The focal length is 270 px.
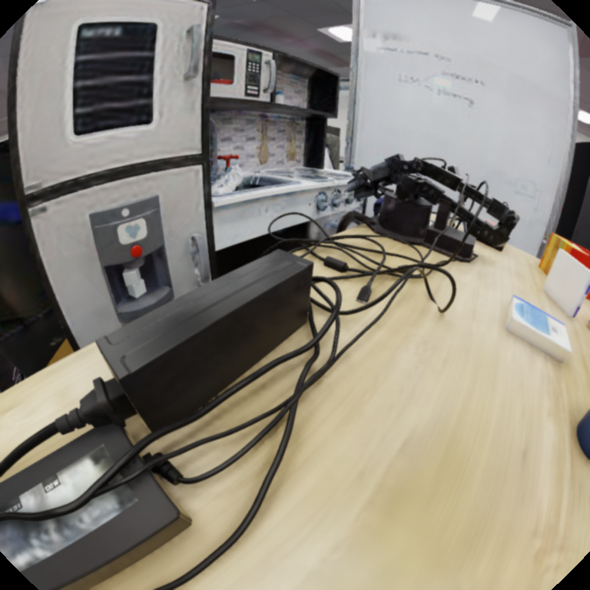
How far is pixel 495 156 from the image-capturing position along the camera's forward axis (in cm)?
81.2

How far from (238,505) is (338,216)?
757mm

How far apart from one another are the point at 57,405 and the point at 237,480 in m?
0.154

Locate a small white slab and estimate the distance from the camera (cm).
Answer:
[565,290], 30.4 cm

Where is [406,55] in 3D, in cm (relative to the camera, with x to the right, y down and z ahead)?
(49.6, -106.1, 78.4)

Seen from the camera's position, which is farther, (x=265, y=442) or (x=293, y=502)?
(x=265, y=442)

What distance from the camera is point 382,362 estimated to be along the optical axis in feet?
0.706

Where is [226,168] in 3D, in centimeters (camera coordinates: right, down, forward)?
(-18.1, -33.3, 64.1)

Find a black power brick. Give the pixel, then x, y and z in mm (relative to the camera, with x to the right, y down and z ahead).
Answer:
[164,357], at (-67, 32, 125)

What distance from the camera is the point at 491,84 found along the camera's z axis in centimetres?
66.1

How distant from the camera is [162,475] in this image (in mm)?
108

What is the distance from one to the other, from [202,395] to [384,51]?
1.423 metres

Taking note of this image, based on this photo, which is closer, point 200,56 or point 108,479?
point 108,479

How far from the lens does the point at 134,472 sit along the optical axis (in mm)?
94

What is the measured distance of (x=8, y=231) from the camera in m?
0.397

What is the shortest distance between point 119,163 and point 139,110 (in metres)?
0.080

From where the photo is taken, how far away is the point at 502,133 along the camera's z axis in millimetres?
747

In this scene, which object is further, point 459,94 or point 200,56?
point 459,94

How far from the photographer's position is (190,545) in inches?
3.50
